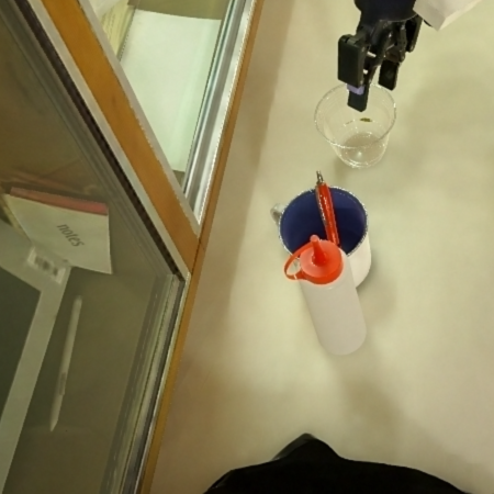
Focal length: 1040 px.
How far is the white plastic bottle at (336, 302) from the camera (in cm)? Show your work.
Physical span ≈ 5.1 cm
Opposite edges: (309, 312), (357, 296)
Apparent span = √((357 - 309)² + (312 - 296)²) = 51 px
Distance from the camera = focal length · physical span / apparent span = 1040 · 5.1 / 51 = 104.0 cm
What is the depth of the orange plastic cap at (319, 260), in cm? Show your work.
Physical span ≈ 4.5 cm
Opposite edges: (302, 278), (335, 245)
Apparent span = √((335 - 302)² + (278 - 245)²) = 47 px
Distance from the camera = focal length · physical span / apparent span = 1040 · 4.5 / 47 = 99.6 cm
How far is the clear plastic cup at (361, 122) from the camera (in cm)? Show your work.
Physical span ≈ 9.4 cm
Opposite edges: (329, 90), (386, 147)
Apparent span = √((386 - 329)² + (147 - 90)²) = 81 px
Distance from the camera = focal length · physical span / apparent span = 1040 · 9.4 / 81 = 120.7 cm
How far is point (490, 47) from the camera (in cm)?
132.1
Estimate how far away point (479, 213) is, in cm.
119.3
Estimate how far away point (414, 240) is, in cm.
118.5
